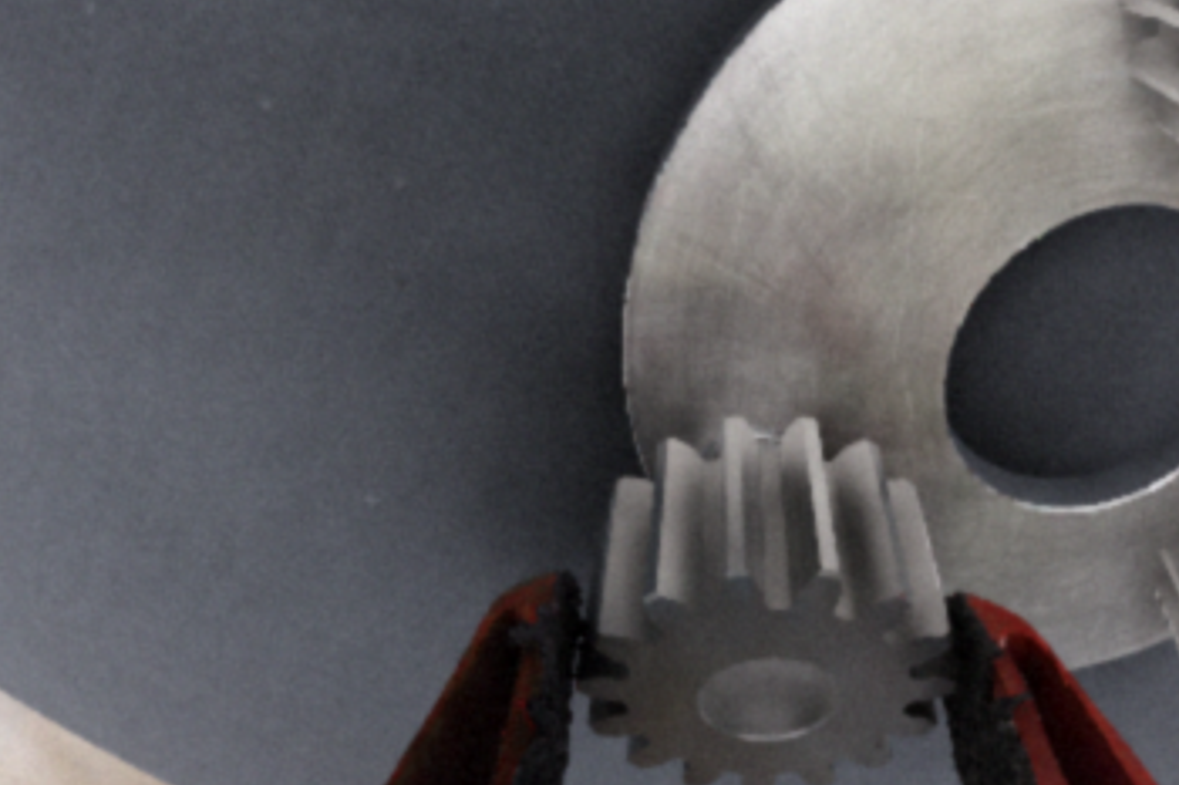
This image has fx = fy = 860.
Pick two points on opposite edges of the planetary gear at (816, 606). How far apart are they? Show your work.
True size ≈ 3.8 cm
Edge pixels: (586, 606), (945, 606)
Apparent size = 945 − 586 = 359 px
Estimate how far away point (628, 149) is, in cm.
10.4
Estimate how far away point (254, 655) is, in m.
0.169
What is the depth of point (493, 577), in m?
0.148
